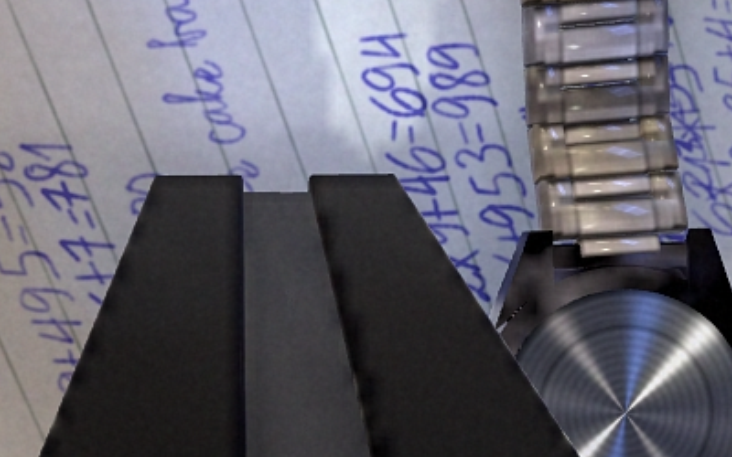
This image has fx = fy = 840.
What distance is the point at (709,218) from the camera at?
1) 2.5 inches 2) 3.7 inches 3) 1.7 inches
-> 2)
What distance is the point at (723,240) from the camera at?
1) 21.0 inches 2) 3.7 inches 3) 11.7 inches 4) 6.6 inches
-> 2)
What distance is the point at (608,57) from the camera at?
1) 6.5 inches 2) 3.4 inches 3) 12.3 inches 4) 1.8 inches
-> 2)
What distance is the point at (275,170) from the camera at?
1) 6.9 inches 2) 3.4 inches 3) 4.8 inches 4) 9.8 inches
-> 2)
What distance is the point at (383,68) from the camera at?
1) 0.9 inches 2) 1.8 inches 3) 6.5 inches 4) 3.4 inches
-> 4)
